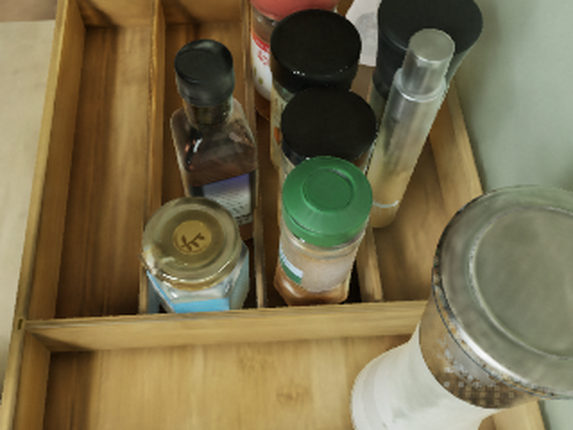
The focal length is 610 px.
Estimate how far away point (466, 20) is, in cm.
29.8
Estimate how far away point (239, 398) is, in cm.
34.6
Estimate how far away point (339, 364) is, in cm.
35.4
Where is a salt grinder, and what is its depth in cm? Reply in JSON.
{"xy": [423, 402], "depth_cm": 25.1}
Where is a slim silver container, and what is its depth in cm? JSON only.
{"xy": [389, 162], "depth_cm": 33.0}
